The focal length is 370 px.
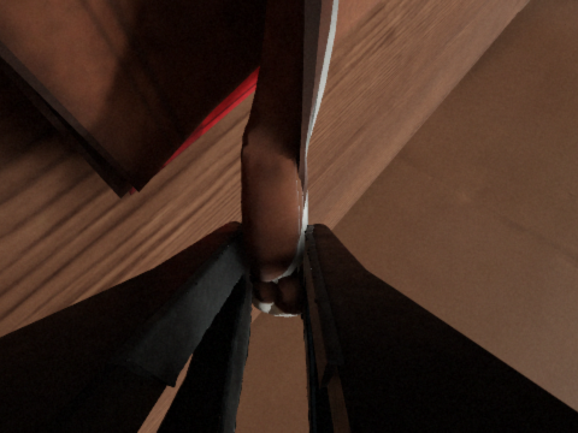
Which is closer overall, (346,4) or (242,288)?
(242,288)

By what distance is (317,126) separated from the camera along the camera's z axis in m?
0.242

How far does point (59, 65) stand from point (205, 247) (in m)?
0.038

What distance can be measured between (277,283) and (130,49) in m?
0.057

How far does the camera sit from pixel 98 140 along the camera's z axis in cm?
7.9

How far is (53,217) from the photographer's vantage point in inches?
4.62

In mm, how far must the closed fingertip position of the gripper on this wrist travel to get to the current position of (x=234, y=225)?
14

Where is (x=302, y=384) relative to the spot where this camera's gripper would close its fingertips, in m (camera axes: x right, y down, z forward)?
(0.017, 0.164, 0.282)

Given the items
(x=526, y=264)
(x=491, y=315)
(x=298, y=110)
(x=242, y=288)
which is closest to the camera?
(x=298, y=110)

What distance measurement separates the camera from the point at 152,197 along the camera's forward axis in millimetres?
150

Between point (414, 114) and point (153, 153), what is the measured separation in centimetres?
44.4

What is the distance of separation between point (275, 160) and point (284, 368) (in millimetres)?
360

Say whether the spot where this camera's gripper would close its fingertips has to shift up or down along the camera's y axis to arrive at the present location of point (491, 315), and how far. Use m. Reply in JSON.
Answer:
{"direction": "down", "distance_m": 0.108}

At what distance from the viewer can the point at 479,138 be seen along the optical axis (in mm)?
556

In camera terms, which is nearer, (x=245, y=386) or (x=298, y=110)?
(x=298, y=110)

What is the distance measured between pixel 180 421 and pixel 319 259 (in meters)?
0.041

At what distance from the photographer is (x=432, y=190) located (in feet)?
1.654

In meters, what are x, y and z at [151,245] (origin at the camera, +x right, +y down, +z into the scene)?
(-0.061, 0.013, 0.168)

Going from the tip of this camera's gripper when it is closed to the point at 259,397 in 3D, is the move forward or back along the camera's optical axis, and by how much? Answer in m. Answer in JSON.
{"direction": "forward", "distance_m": 0.275}

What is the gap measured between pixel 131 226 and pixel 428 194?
1.425 feet

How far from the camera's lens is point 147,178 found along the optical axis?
0.341 ft

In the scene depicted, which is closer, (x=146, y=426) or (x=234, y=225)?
(x=234, y=225)

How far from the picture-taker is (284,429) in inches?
14.03

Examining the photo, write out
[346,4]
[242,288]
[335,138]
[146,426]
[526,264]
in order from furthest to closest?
[526,264] > [146,426] > [335,138] > [346,4] > [242,288]

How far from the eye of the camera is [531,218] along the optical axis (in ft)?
1.591

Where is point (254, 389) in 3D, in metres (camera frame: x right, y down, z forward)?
(-0.034, 0.174, 0.374)

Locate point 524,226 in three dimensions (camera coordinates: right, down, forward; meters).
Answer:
(0.313, 0.014, 0.478)
